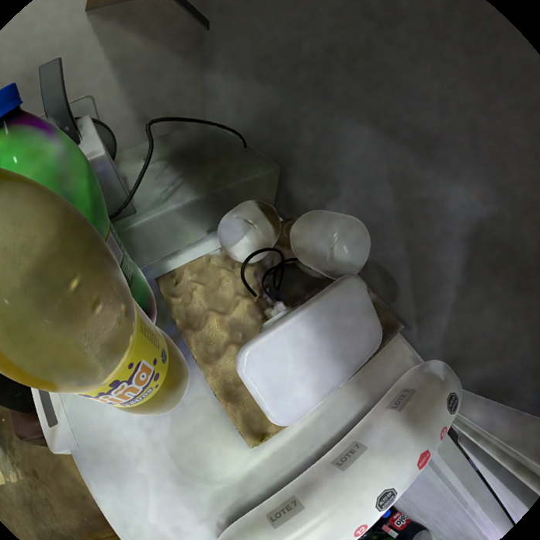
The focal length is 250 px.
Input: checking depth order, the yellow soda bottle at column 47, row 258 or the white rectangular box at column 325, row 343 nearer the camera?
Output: yellow soda bottle
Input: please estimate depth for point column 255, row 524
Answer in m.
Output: 0.143
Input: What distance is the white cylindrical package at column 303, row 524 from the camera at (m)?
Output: 0.131
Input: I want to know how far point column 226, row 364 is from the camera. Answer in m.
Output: 0.283
